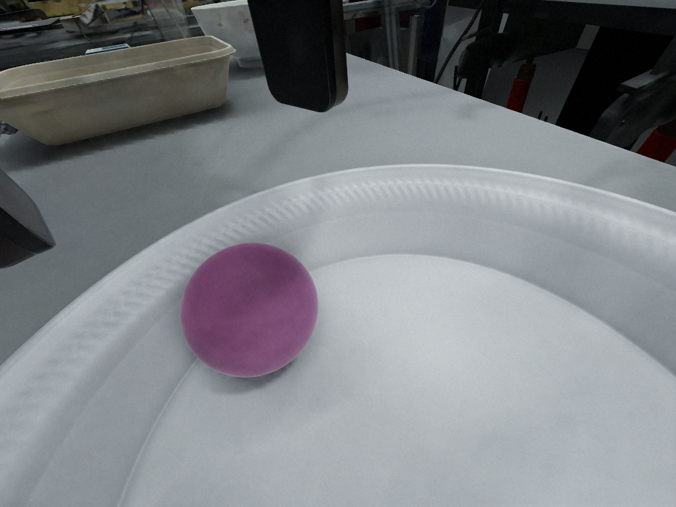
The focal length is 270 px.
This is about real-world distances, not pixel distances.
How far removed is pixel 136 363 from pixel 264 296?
0.053m

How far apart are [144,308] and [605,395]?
5.55 inches

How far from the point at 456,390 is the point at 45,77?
1.600 ft

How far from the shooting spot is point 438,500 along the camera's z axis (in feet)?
0.213

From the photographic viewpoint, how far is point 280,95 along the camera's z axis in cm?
6.9

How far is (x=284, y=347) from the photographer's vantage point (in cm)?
7.1

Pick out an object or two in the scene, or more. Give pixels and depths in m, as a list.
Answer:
- pink ball (232,288): 0.066 m
- beige cutlery box (78,90): 0.231 m

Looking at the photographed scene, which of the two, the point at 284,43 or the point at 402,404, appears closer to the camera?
the point at 284,43

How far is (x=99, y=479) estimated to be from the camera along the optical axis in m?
0.069

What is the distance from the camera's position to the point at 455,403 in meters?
0.079

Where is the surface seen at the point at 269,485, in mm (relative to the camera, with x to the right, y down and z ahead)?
(-17, 59, 69)

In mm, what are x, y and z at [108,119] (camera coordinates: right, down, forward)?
(-218, -127, 260)

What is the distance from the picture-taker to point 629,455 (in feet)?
0.222

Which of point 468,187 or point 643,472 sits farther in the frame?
point 468,187

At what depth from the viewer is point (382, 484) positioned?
6.8 centimetres

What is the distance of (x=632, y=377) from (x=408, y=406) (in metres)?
0.065

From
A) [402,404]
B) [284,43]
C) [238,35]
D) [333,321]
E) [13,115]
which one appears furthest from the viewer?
[238,35]

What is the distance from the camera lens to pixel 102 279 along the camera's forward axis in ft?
0.300
